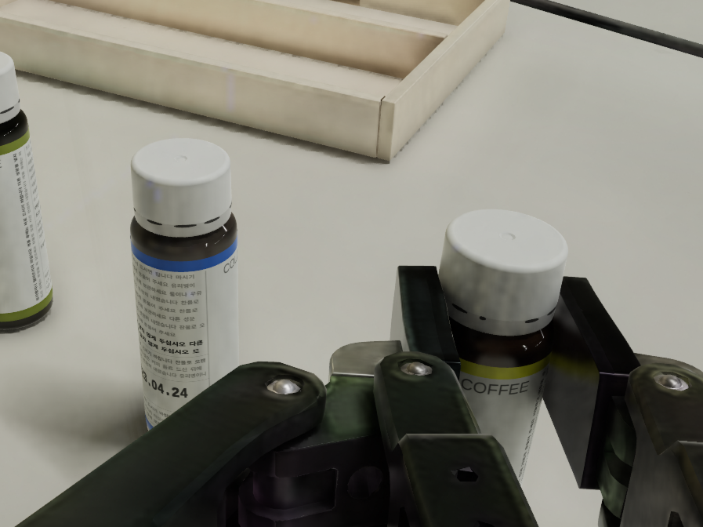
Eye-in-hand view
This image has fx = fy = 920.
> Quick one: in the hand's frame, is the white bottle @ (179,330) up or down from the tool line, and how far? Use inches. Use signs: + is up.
-0.7
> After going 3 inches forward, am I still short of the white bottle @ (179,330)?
No
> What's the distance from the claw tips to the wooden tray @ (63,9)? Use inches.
15.8
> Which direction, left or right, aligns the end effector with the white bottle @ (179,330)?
left
